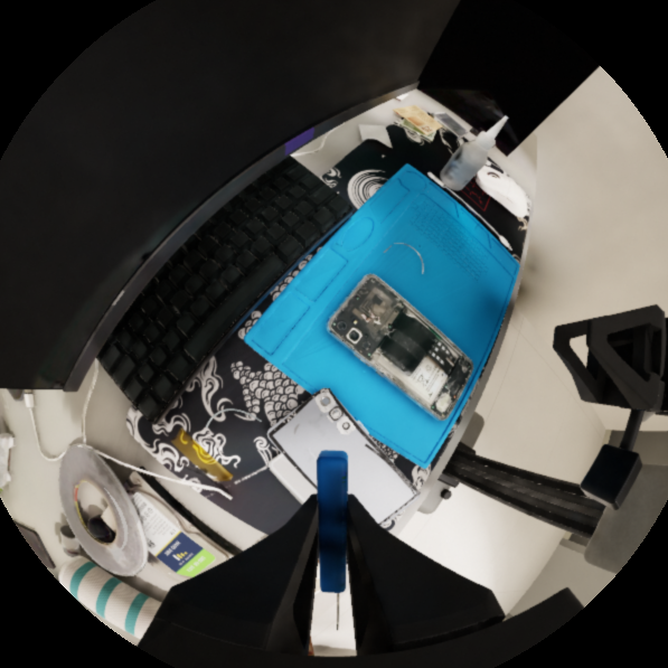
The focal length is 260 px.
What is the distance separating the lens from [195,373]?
0.20m

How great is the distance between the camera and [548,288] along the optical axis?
1.00m

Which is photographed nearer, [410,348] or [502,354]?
[410,348]

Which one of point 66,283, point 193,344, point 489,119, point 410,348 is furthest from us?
point 489,119

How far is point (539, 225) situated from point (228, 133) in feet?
3.94

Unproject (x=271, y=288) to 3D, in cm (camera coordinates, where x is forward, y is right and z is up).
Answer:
(22.5, -5.7, 4.1)

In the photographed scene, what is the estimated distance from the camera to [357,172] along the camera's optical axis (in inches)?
11.41

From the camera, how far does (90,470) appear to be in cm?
16.1

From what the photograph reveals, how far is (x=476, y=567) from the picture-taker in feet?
3.20

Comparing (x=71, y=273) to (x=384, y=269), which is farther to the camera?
(x=384, y=269)

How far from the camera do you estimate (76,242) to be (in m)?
0.07

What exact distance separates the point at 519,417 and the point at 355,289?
1.50 meters

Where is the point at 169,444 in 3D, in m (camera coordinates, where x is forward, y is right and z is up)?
(0.201, -0.161, -0.109)

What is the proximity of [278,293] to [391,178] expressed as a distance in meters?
0.22

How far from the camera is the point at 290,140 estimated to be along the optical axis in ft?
0.56

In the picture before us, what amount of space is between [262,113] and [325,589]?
265 millimetres

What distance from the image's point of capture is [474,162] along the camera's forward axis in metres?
0.25
